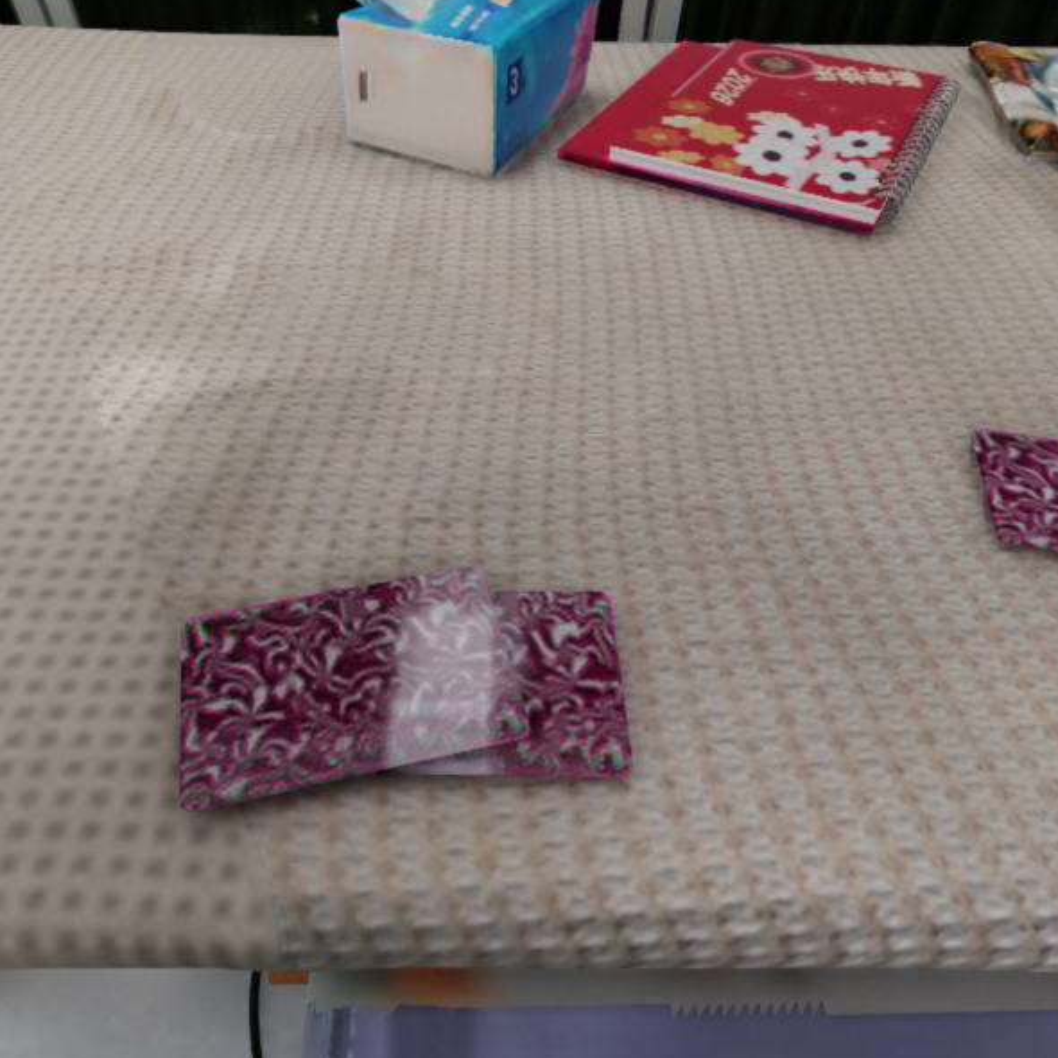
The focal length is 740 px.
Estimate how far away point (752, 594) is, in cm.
22.5
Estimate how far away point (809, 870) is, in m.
0.17
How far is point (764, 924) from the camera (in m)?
0.17
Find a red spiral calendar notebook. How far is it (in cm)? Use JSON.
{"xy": [712, 137], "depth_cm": 40.4}
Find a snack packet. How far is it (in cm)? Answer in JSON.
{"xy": [1015, 79], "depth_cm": 46.0}
